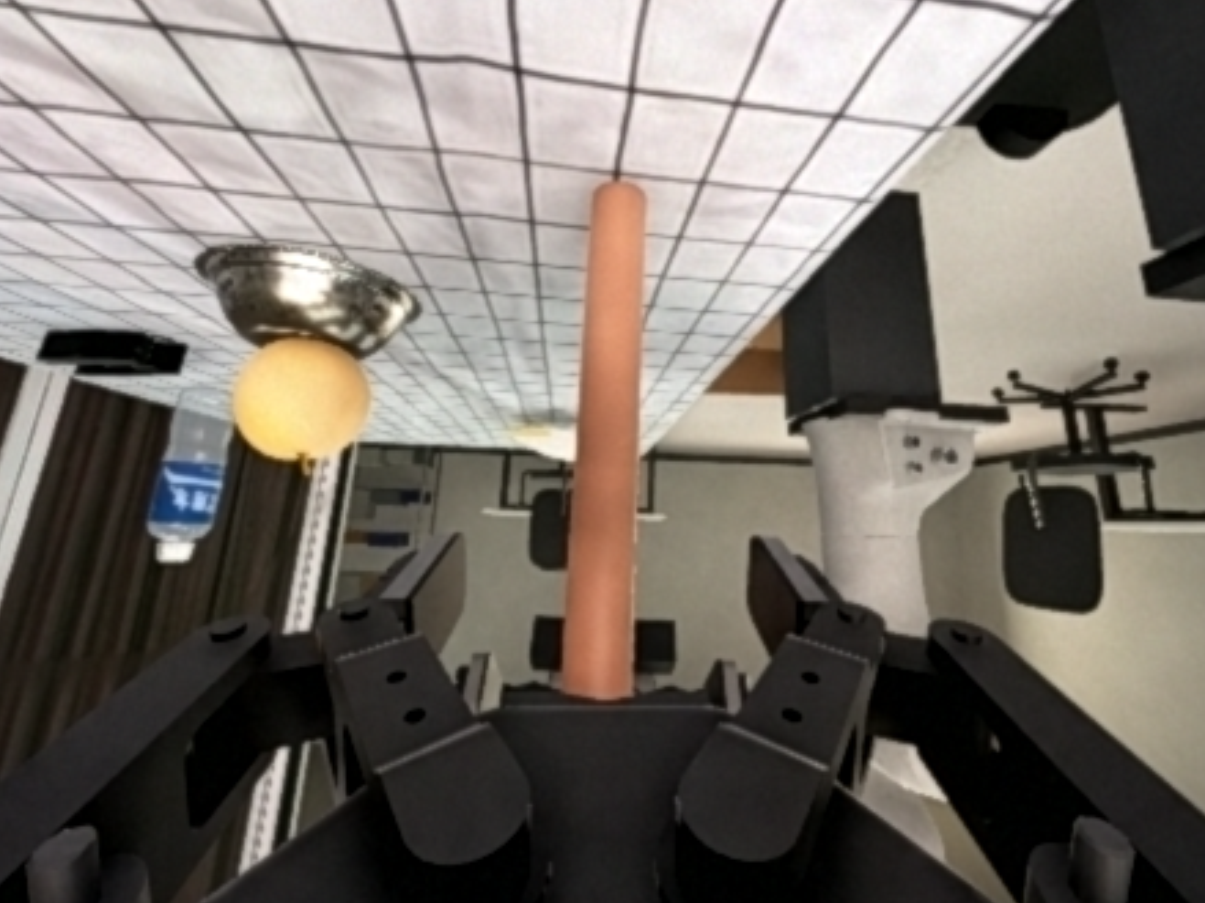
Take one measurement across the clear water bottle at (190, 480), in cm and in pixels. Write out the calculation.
Real size: about 18.3 cm
Edges: (175, 542), (213, 387)
Apparent size = sqrt((213 - 175)^2 + (542 - 387)^2) = 160 px
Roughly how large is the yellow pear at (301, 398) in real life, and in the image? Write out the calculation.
Real size: about 7.4 cm
Edges: (274, 455), (329, 343)
Apparent size = sqrt((329 - 274)^2 + (455 - 343)^2) = 125 px
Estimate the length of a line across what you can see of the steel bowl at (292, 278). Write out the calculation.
Real size: about 5.3 cm
Edges: (301, 337), (311, 250)
Apparent size = sqrt((311 - 301)^2 + (337 - 250)^2) = 88 px
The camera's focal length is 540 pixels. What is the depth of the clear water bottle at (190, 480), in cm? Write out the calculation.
Distance = focal length * real size / apparent size = 540 * 18.3 / 160 = 61.8 cm
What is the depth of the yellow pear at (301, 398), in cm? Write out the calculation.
Distance = focal length * real size / apparent size = 540 * 7.4 / 125 = 32.0 cm
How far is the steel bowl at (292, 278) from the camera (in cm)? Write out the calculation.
Distance = focal length * real size / apparent size = 540 * 5.3 / 88 = 32.5 cm
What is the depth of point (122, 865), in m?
0.060
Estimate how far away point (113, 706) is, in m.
0.074
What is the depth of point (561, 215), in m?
0.271
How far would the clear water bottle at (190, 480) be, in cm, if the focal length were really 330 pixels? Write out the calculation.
Distance = focal length * real size / apparent size = 330 * 18.3 / 160 = 37.7 cm
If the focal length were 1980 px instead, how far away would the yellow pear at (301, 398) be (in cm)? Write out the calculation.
Distance = focal length * real size / apparent size = 1980 * 7.4 / 125 = 117.2 cm
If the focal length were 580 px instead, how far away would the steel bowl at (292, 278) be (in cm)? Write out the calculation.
Distance = focal length * real size / apparent size = 580 * 5.3 / 88 = 34.9 cm
